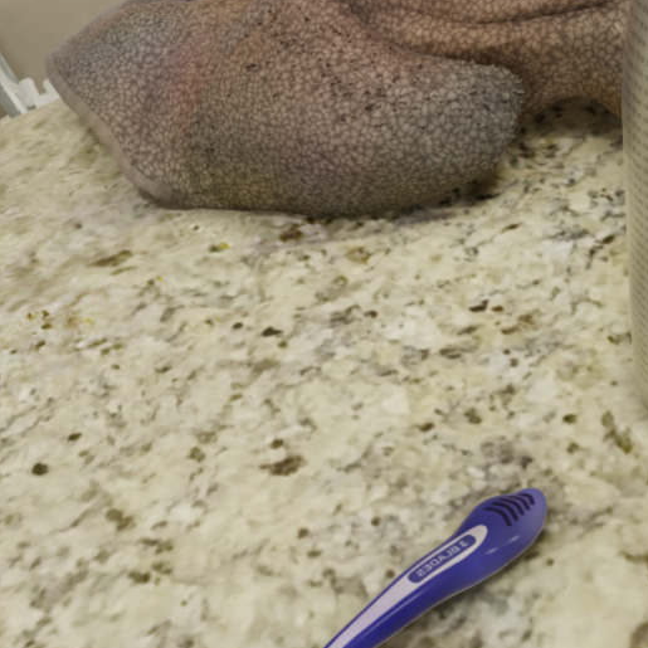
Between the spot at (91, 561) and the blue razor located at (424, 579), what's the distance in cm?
12.0 cm
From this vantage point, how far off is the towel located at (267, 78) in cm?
45.0 cm
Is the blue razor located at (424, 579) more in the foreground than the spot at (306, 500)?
yes
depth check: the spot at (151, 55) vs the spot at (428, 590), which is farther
the spot at (151, 55)
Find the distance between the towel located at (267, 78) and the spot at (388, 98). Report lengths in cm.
5.2 cm
